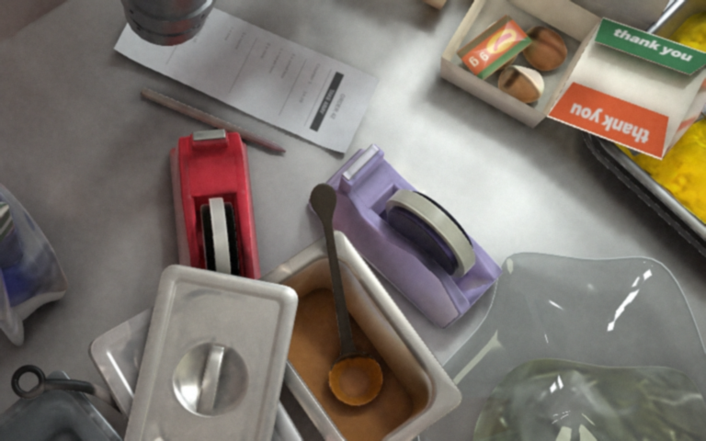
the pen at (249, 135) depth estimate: 4.4 feet.
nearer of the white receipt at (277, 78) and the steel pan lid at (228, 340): The steel pan lid.
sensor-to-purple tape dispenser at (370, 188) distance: 4.2 feet.
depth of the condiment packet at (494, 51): 4.4 feet.
